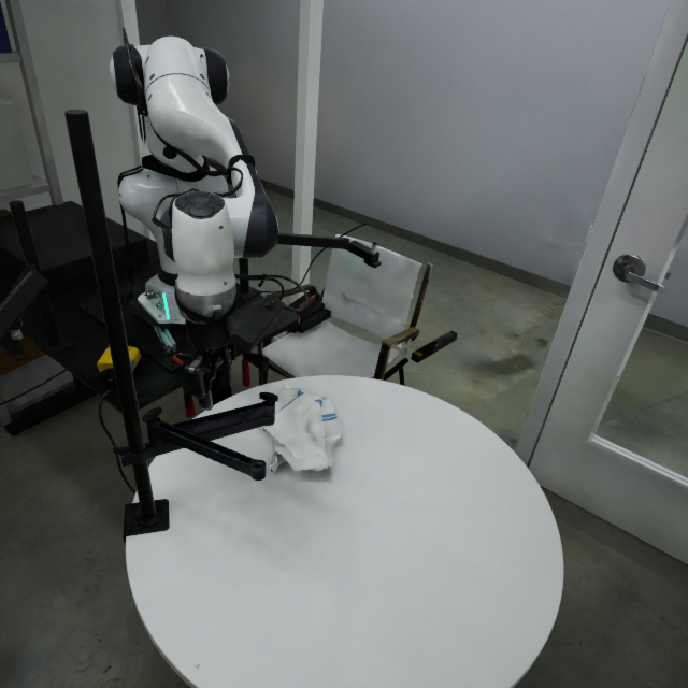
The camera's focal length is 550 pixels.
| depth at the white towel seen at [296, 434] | 1.28 m |
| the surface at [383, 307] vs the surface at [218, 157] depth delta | 1.26 m |
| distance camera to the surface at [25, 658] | 1.54 m |
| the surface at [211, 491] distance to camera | 1.19 m |
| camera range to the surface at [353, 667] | 0.91 m |
